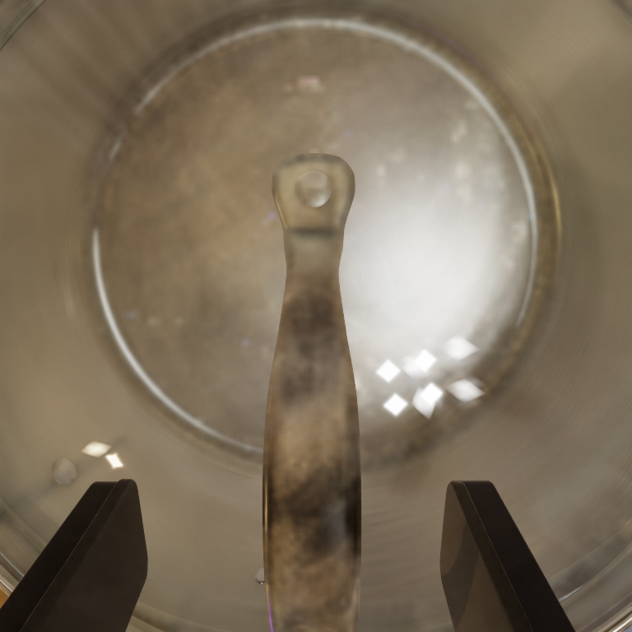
Under 1.1 inches from my fingertips to the spot at pixel (302, 218)?
No.
What planar move lines the claw up with the spot at pixel (341, 214), no forward motion (inches)? Round it.
0 inches right; 2 inches up.
Checking: how far is the spot at pixel (313, 248) from my camera right now (inches)? Round it.
Around 3 inches.
